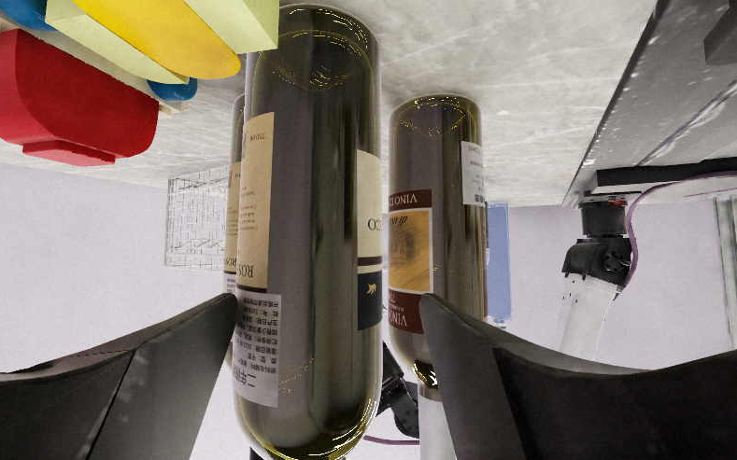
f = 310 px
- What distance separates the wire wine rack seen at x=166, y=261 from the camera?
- 493 mm
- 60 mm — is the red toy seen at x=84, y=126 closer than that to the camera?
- no
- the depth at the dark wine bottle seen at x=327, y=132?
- 133 mm
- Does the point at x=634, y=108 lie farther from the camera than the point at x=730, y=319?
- no
